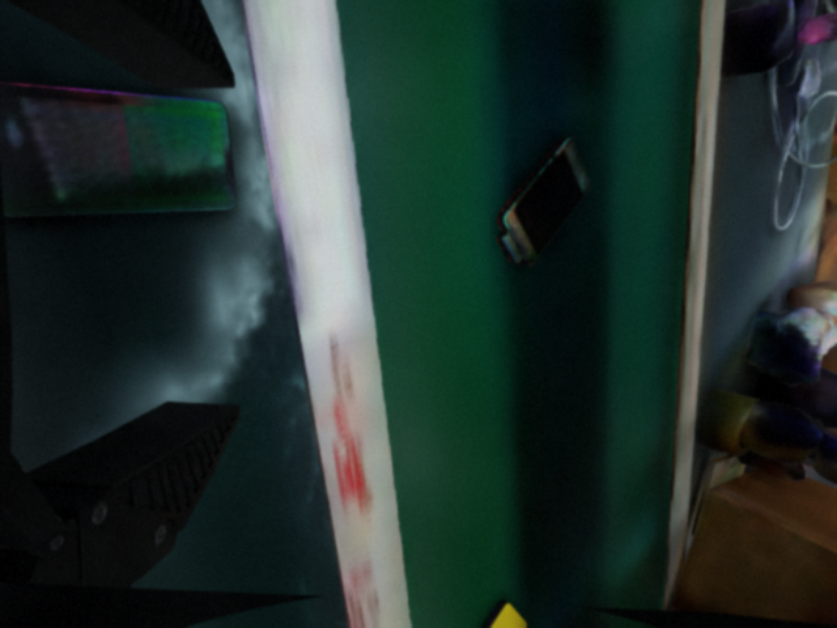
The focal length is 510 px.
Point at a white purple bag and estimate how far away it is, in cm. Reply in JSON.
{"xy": [790, 351], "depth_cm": 65.2}
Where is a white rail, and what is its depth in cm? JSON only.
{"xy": [343, 433], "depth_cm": 31.3}
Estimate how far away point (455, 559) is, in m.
0.41
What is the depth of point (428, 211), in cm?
32.8
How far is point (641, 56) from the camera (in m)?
0.44
